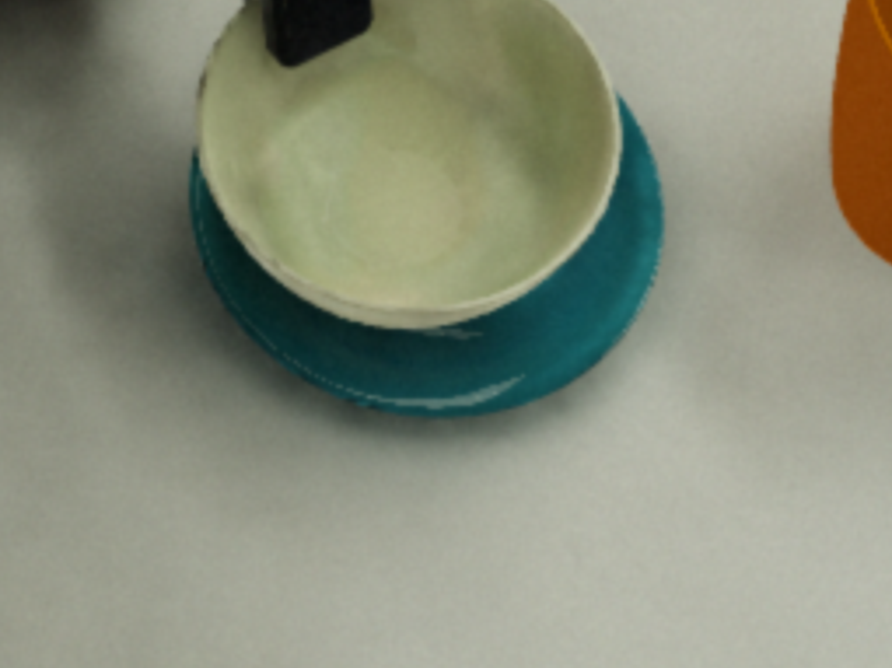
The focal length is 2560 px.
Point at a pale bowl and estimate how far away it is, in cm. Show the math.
Pixel: (330, 173)
Endpoints: (220, 207), (604, 69)
Span in the image = √((604 − 220)² + (207 − 69)²) = 408 px
Physical span ≈ 8.0 cm
Distance from the camera = focal length × physical span ÷ span in the image = 2560 × 8.0 ÷ 408 = 50.2 cm
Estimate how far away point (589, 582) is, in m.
0.513
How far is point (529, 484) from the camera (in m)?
0.521
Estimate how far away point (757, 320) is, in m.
0.539
